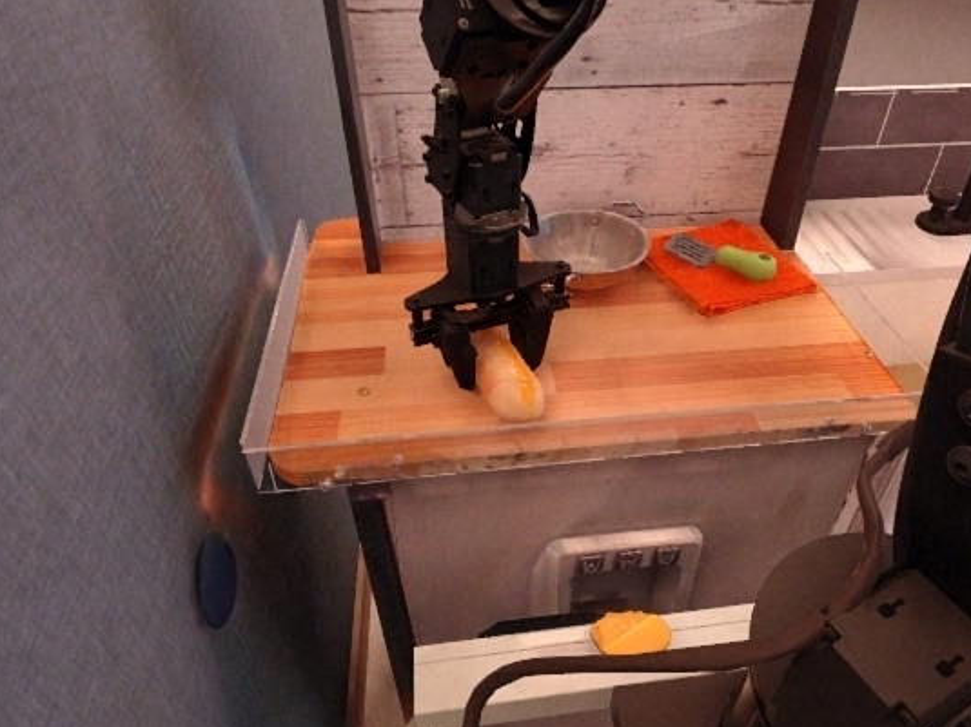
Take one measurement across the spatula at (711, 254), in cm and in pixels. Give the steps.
True size ≈ 8.9 cm
Edges: (664, 243), (776, 271)
Size in the image = √((776 - 664)² + (271 - 243)²) = 115 px
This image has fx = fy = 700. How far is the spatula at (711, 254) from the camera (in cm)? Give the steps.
Distance = focal length × true size / size in the image = 700 × 8.9 / 115 = 54.2 cm
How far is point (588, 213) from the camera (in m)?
0.563
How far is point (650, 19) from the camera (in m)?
0.494
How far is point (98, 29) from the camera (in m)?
0.378
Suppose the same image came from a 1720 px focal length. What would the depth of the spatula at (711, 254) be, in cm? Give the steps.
Distance = focal length × true size / size in the image = 1720 × 8.9 / 115 = 133.1 cm
